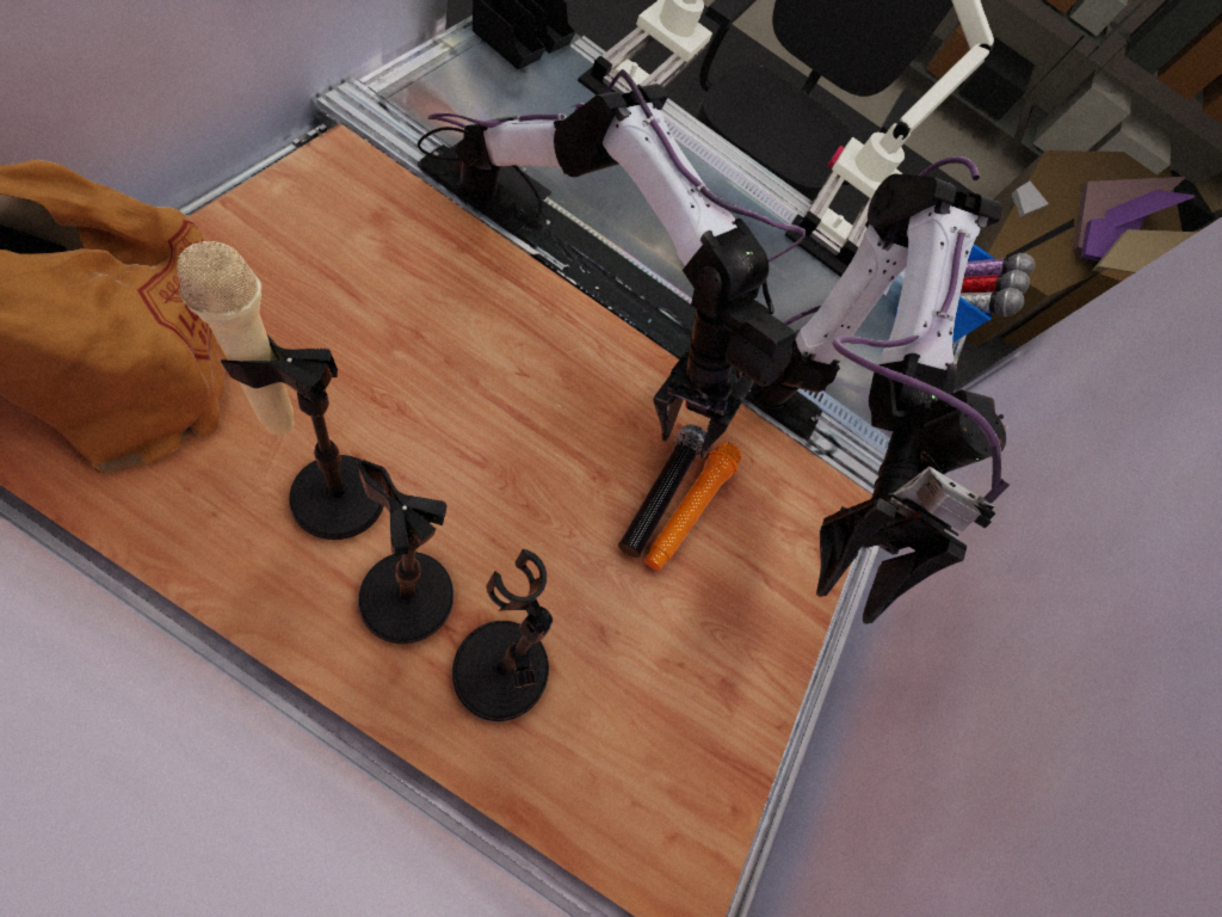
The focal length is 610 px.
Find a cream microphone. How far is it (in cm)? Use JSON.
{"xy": [233, 284], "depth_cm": 41.7}
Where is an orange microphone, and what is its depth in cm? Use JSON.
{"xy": [697, 502], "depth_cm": 88.7}
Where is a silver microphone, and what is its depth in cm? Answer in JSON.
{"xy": [1003, 300], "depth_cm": 112.3}
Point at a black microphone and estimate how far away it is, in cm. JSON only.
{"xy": [678, 463], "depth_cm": 90.0}
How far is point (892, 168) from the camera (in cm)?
128.9
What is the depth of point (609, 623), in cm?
81.3
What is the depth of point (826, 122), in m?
2.007
